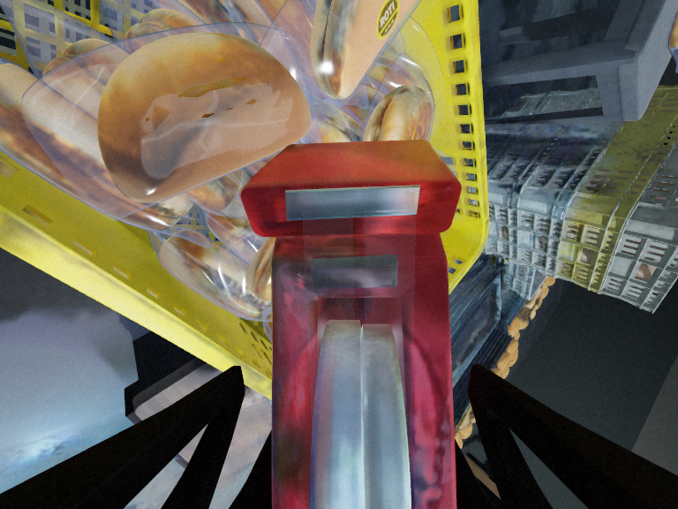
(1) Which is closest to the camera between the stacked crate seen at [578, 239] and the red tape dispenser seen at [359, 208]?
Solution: It's the red tape dispenser.
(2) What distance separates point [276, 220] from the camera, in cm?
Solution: Around 7.1 centimeters.
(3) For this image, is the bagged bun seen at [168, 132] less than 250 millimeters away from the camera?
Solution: yes
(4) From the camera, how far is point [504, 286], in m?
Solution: I'd say 1.498 meters.
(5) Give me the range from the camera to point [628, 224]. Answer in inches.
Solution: It's about 28.6 inches away.
